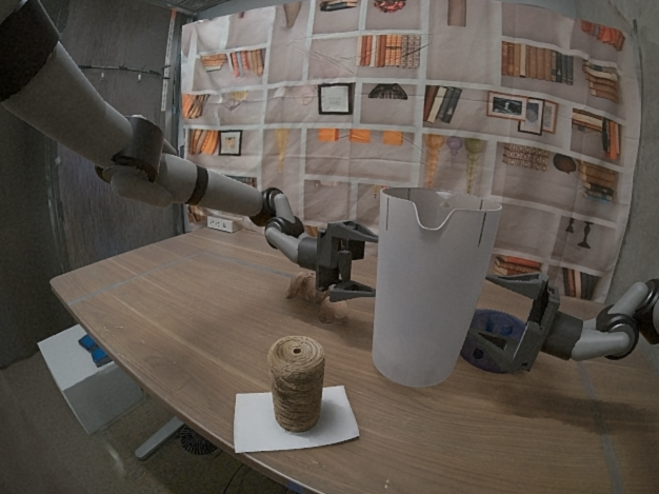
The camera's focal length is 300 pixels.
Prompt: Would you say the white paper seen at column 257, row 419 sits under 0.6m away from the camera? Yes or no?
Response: yes

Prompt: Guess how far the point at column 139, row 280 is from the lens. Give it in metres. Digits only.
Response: 0.677

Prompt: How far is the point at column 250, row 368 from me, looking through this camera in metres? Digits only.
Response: 0.439

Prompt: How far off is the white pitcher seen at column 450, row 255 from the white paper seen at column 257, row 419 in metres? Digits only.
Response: 0.309

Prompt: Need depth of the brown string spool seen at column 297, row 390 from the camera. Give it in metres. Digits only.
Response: 0.298

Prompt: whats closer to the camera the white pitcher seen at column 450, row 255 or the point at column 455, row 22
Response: white pitcher seen at column 450, row 255

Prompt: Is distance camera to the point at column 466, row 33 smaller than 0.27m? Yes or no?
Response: no

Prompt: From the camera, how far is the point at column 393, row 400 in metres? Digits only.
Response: 0.388

